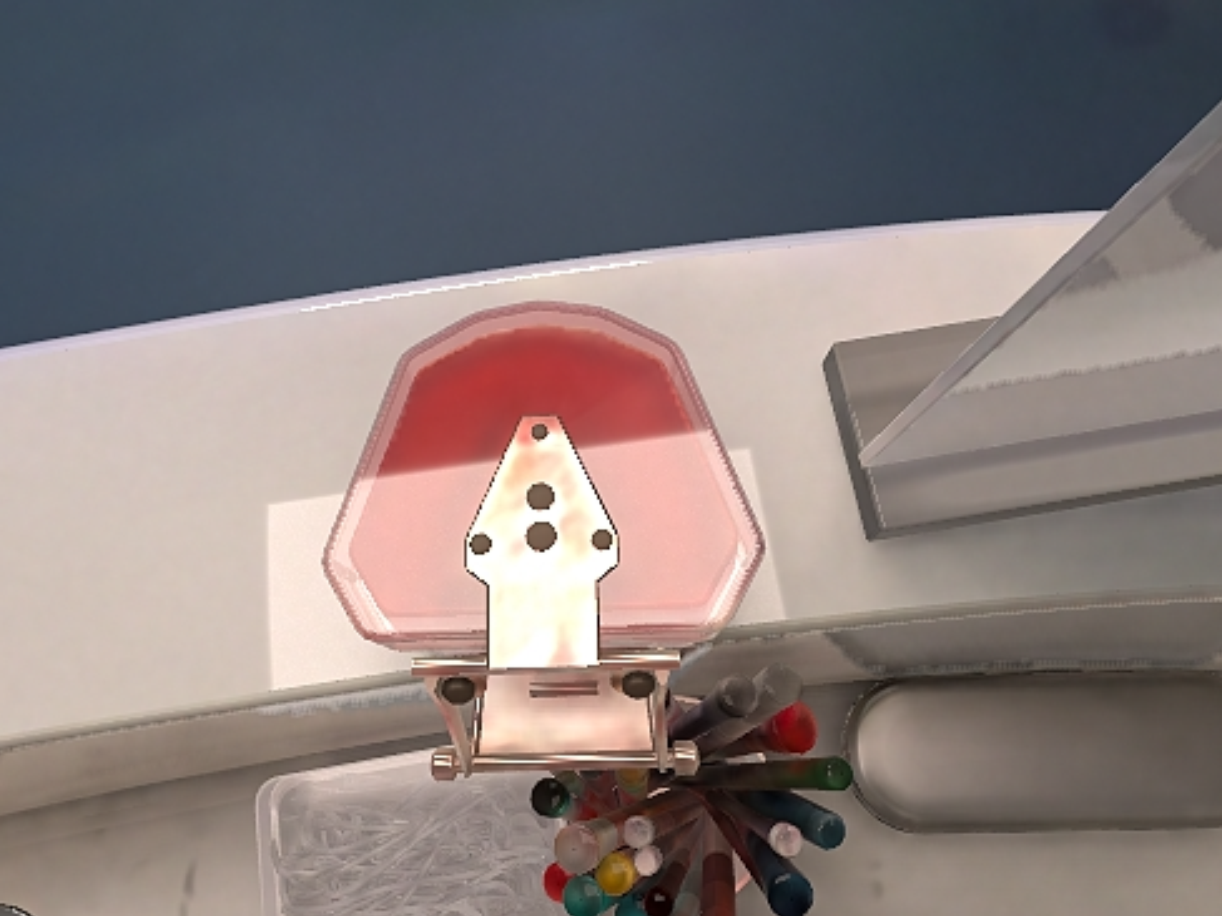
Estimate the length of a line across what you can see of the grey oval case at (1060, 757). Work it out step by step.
True span: about 6.2 cm
Endpoints: (1059, 673), (1062, 830)
Span in pixels = sqrt((1062 - 1059)^2 + (830 - 673)^2) = 157 px
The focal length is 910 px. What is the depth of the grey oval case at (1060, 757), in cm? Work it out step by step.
Distance = focal length * true span / span in pixels = 910 * 6.2 / 157 = 35.9 cm
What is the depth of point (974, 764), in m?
0.371
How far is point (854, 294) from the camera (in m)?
0.243
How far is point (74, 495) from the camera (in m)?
0.234
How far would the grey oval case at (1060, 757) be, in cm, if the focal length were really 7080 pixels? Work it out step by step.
Distance = focal length * true span / span in pixels = 7080 * 6.2 / 157 = 279.6 cm
